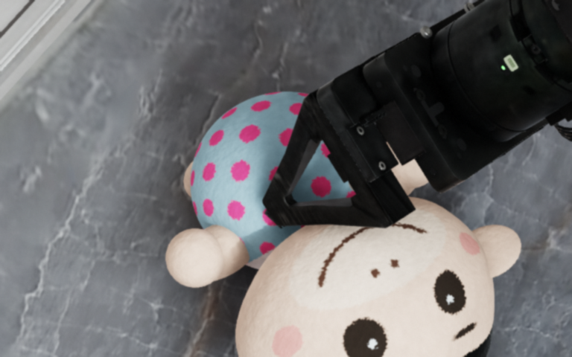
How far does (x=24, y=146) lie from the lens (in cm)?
101.8

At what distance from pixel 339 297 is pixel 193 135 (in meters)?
0.178

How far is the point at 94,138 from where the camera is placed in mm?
1019

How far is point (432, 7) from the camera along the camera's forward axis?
3.455 feet

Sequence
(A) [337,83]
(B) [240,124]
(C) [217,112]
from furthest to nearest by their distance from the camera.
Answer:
(C) [217,112] → (B) [240,124] → (A) [337,83]

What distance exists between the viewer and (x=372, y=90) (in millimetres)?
864

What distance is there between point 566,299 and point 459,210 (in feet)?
0.230

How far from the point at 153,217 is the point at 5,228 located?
7.4 cm

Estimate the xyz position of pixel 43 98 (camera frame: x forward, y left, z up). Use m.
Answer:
(1.031, 0.126, 0.042)

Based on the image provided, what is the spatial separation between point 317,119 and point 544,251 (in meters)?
0.179

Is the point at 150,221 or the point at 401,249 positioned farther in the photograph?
the point at 150,221

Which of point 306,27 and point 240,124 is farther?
point 306,27

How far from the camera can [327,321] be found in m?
0.873

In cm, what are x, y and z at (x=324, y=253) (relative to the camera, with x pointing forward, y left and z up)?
(88.5, -1.7, -3.3)

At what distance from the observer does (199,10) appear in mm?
1054

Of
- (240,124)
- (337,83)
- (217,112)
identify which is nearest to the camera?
(337,83)

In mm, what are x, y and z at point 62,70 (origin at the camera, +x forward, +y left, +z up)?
(1038, 117, 57)

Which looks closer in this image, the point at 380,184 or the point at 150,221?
the point at 380,184

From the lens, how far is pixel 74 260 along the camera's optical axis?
988mm

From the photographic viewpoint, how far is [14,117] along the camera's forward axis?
40.37 inches

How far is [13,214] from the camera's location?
1.000 m

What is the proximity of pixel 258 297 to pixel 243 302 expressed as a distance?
0.67 inches

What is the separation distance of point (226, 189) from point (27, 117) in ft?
0.473
